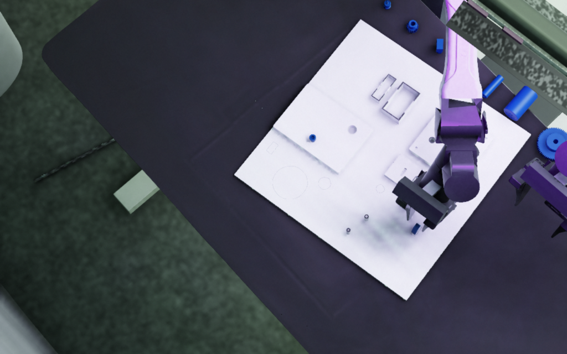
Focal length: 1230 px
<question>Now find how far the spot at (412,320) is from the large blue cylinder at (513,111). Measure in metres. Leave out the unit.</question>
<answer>0.42</answer>
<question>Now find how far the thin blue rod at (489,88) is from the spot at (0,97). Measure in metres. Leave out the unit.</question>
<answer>1.41</answer>
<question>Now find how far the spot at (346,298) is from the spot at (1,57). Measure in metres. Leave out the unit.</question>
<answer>1.27</answer>
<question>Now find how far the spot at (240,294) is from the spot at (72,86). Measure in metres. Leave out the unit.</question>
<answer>0.84</answer>
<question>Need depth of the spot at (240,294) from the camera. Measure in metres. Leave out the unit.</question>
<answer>2.96</answer>
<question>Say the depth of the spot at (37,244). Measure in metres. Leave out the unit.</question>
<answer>3.02</answer>
